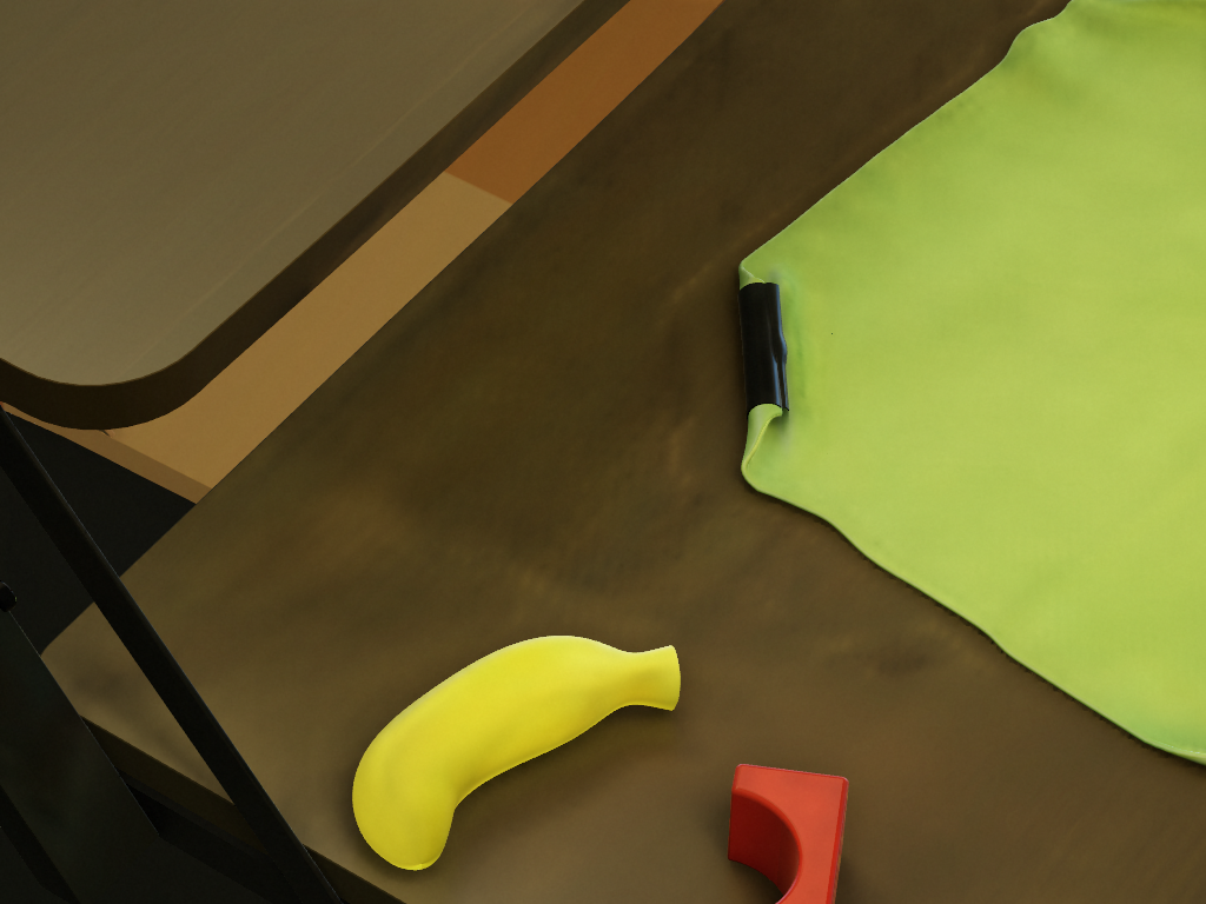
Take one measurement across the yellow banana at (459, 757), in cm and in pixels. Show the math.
Actual size ≈ 8.5 cm
Endpoints: (357, 823), (625, 652)
Size in the image = √((625 - 357)² + (823 - 652)²) = 318 px
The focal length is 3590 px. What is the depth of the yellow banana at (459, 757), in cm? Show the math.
Distance from the camera = focal length × actual size / size in the image = 3590 × 8.5 / 318 = 96.0 cm
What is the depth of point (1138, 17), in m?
1.137
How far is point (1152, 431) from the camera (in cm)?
101.1
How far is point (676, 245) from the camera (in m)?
1.064
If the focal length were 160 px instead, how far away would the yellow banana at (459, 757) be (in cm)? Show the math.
Distance from the camera = focal length × actual size / size in the image = 160 × 8.5 / 318 = 4.3 cm
